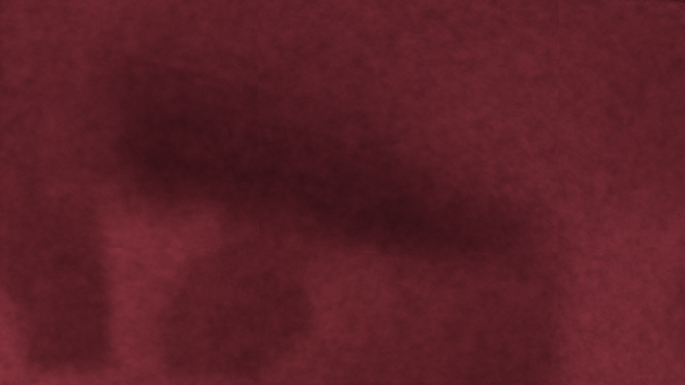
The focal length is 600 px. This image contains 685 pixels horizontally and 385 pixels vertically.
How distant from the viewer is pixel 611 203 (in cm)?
10.7

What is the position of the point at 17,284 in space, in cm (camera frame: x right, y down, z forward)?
(-5.6, 1.6, 10.4)

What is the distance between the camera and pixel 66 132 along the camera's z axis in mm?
101

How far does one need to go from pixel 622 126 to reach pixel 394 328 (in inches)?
2.10

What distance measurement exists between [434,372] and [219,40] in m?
0.066

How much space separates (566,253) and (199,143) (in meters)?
0.065

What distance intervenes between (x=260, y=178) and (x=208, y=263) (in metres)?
0.018

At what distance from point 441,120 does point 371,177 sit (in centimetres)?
1.5

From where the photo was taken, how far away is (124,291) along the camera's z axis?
10.5cm

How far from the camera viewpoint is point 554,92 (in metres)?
0.103

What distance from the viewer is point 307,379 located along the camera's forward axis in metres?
0.105

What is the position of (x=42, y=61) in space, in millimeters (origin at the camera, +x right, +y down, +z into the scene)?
(-49, -22, 99)

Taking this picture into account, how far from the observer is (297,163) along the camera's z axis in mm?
101

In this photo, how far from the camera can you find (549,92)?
103mm

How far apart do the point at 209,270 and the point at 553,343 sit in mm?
61

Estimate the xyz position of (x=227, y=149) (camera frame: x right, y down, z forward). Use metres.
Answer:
(-0.019, -0.007, 0.101)

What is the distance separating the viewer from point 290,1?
0.329 ft

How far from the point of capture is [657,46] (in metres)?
0.105
